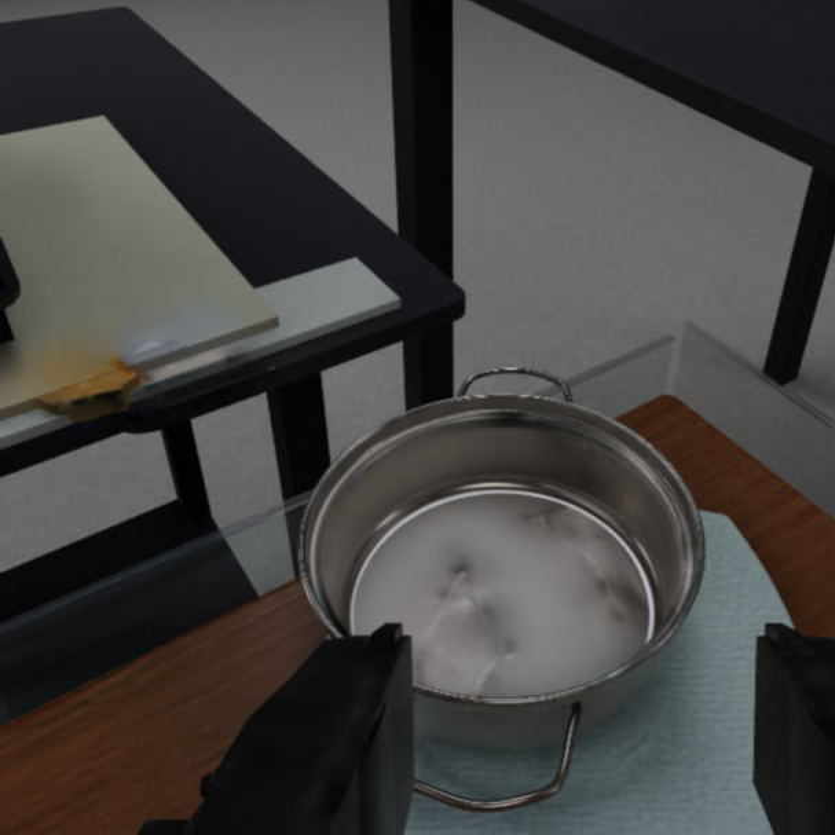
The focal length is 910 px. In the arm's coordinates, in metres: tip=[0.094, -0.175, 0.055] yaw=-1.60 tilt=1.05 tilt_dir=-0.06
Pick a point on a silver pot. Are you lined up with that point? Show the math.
Silver pot: at (458, 542)
Spot straight below the gripper: below the image
Gap right in the image: about -0.025 m
Gap up in the image: about 0.100 m
Image right, in the arm's axes = (cos(yaw), sin(yaw)) = (cos(-1.60), sin(-1.60)) = (-0.029, -1.000)
Image up, in the arm's axes = (-sin(yaw), cos(yaw)) = (1.000, -0.029)
Move = gap right * image right + gap up * image up = -0.025 * (-0.029, -1.000) + 0.100 * (1.000, -0.029) = (0.101, 0.022) m
New position = tip + move = (0.094, -0.175) + (0.101, 0.022) = (0.195, -0.153) m
Length of the move = sqrt(0.101^2 + 0.022^2) = 0.103 m
Lined up (within 0.02 m)? 0.103 >= 0.02, so no
